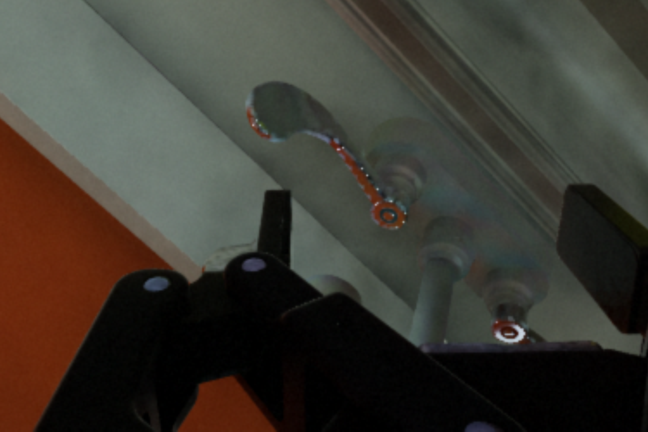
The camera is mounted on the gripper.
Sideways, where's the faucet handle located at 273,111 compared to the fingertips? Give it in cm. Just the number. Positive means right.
-4.5
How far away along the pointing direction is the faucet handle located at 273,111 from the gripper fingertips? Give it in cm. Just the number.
11.0
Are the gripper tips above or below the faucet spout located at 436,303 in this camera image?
above
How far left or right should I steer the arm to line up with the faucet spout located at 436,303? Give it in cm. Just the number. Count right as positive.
4.0
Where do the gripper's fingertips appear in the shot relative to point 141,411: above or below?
above
